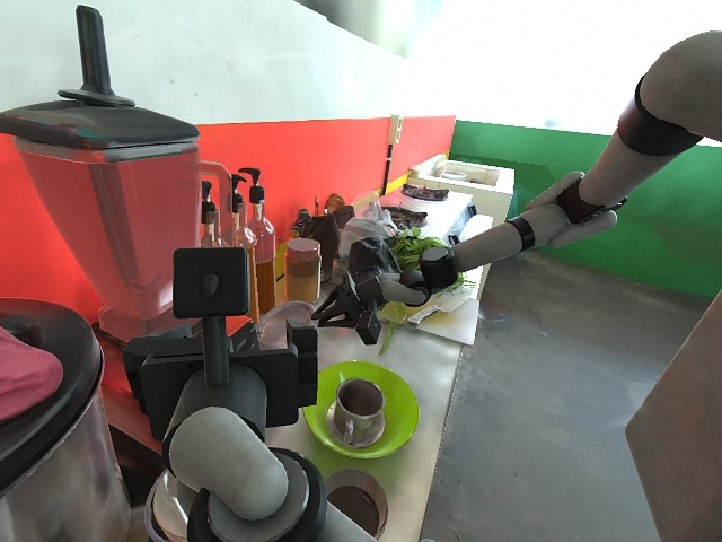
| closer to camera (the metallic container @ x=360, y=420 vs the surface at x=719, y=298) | surface at x=719, y=298 |
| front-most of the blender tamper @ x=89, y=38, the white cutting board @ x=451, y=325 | blender tamper |
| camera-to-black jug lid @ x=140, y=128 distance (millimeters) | 295 |
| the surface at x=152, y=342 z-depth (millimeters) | 231 |
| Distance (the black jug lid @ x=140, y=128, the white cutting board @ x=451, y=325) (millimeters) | 696 |
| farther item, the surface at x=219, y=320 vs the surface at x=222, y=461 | surface at x=219, y=320 |
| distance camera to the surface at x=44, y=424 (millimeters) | 207 |
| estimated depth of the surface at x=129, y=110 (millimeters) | 310 |
